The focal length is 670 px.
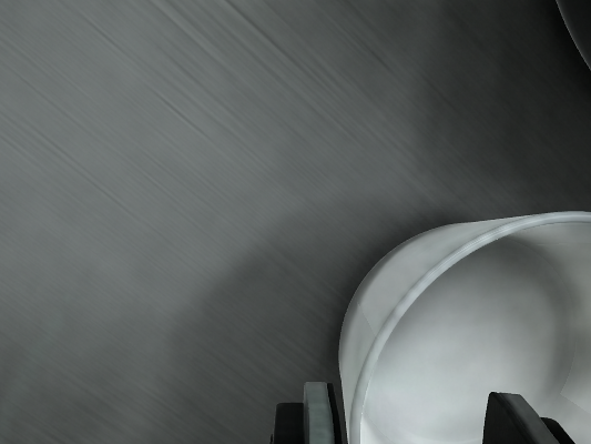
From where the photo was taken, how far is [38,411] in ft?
0.819

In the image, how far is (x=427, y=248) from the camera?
225mm

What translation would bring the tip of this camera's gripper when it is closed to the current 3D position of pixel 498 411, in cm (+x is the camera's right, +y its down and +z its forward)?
(1.9, -0.6, -1.1)

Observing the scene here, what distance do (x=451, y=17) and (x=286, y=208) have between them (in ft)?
0.311

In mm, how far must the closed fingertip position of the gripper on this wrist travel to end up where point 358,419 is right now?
38

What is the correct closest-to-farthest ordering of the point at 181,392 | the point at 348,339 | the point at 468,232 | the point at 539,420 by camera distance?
the point at 539,420 < the point at 468,232 < the point at 348,339 < the point at 181,392

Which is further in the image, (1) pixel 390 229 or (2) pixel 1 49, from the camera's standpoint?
(1) pixel 390 229

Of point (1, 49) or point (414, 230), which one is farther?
point (414, 230)

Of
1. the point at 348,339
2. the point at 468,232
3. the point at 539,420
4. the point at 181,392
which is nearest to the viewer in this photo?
the point at 539,420

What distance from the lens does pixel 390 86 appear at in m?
0.255

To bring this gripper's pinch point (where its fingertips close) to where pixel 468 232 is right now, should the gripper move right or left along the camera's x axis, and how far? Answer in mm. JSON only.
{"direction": "right", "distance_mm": 28}

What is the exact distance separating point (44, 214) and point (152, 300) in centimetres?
5.0

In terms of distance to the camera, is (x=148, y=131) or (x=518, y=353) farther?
(x=518, y=353)

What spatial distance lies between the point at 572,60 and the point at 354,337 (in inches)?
5.58

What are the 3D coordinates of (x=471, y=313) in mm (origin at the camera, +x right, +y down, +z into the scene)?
(70, 37, 271)

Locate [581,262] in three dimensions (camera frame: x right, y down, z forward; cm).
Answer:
(10.7, 1.5, 25.4)

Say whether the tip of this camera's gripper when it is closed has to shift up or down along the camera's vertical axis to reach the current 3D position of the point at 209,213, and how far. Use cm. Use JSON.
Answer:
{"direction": "up", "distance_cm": 5.2}

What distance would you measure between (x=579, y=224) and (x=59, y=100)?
0.176m

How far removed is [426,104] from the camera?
0.259 meters

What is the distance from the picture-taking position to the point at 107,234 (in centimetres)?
24.3

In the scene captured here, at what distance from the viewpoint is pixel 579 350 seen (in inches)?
10.95

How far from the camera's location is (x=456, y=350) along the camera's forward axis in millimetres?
273

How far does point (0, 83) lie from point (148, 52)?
2.00 inches

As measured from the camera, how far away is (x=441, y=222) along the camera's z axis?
0.884 ft

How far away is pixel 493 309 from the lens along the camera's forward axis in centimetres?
27.3

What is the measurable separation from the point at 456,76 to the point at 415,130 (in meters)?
0.026

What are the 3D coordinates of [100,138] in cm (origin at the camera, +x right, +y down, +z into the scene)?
(-6.9, -3.0, 23.7)
